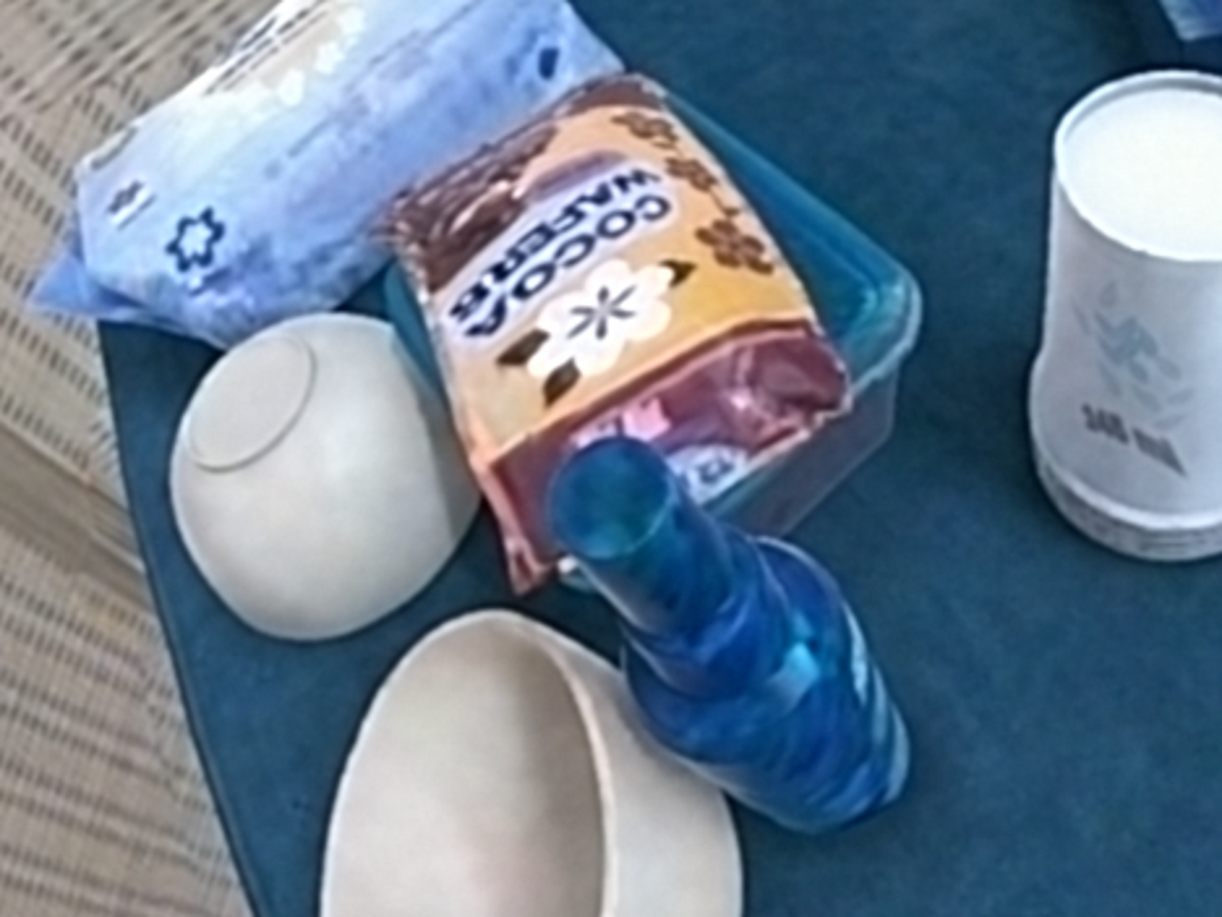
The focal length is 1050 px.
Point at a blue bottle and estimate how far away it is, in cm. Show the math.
Location: (761, 670)
Edge pixels: (689, 765), (850, 617)
Apparent span = sqrt((850 - 689)^2 + (765 - 617)^2) = 219 px
Actual span ≈ 3.5 cm
Distance = focal length * actual span / apparent span = 1050 * 3.5 / 219 = 16.8 cm
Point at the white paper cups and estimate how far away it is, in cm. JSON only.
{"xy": [1186, 367], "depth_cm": 18.1}
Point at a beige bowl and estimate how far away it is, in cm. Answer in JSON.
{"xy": [489, 795], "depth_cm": 25.9}
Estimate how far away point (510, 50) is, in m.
0.390
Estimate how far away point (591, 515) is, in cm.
13.0
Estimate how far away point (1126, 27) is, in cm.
32.9
